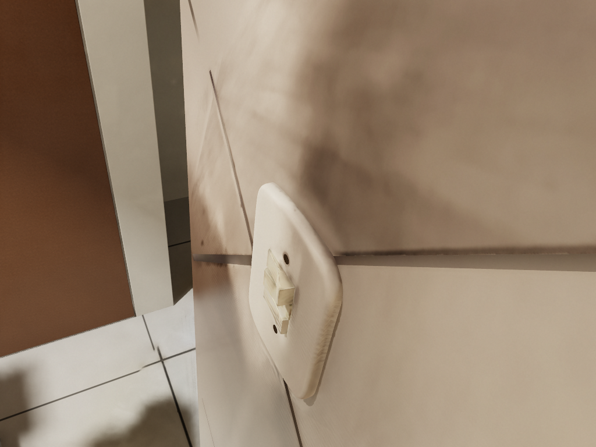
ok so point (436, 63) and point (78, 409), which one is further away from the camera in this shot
point (78, 409)
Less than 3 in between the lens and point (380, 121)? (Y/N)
N
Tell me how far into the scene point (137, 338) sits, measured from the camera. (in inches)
60.5 in
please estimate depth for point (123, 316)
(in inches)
61.6 in
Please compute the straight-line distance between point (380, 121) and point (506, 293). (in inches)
2.8 in
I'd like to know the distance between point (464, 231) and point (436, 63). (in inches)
1.9 in
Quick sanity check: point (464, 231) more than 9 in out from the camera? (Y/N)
N
